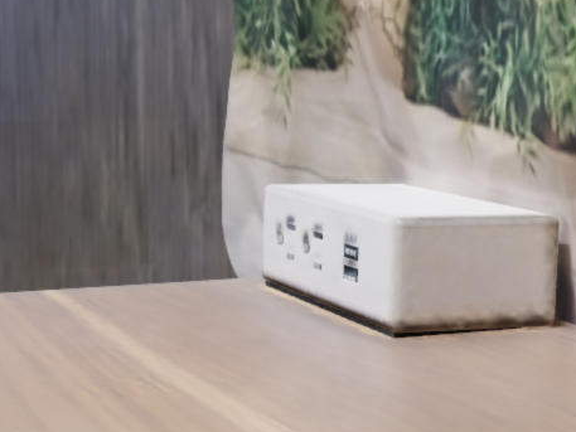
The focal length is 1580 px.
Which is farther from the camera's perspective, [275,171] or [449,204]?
[275,171]

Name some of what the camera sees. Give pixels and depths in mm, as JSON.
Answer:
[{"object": "white box", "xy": [449, 278], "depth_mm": 596}]

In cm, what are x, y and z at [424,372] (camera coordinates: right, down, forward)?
(4.6, 5.3, 53.4)

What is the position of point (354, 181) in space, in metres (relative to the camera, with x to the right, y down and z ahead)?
(0.034, -0.017, 0.805)

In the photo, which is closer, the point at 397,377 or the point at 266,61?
the point at 397,377

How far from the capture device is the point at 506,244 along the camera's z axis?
604 mm

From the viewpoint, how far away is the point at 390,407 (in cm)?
48.4

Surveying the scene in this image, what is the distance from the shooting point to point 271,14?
0.846 metres

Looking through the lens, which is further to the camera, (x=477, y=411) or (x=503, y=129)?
(x=503, y=129)

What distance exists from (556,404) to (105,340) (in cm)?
18.2

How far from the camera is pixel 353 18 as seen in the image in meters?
0.773

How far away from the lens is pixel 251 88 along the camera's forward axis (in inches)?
34.66

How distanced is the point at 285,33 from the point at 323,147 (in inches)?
2.54

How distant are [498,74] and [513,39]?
0.021 meters

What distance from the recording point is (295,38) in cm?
82.4

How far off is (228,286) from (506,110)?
6.03 inches

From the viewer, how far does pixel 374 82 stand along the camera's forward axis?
2.511 feet

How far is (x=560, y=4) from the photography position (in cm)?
58.4
